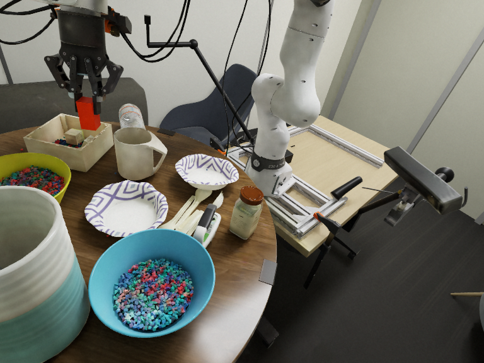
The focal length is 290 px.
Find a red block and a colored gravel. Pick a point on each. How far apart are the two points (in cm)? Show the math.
Red block: at (82, 104), depth: about 55.7 cm
Colored gravel: at (138, 302), depth: about 42.9 cm
Difference in the image plane: about 36.6 cm
Depth difference = 55.7 - 42.9 = 12.8 cm
Straight-line distance = sqrt(difference in the image plane^2 + depth difference^2) = sqrt(36.6^2 + 12.8^2) = 38.8 cm
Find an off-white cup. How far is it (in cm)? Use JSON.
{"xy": [127, 145], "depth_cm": 59.8}
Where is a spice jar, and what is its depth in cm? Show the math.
Pixel: (242, 211)
Opposite edges: (231, 215), (257, 222)
Span in pixels = sqrt((257 - 231)^2 + (222 - 215)^2) = 27 px
True span: about 5.3 cm
Depth = focal length * true span / span in pixels = 290 * 5.3 / 27 = 56.9 cm
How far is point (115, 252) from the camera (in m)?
0.448
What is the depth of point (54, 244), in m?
0.298
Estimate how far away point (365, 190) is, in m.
1.230
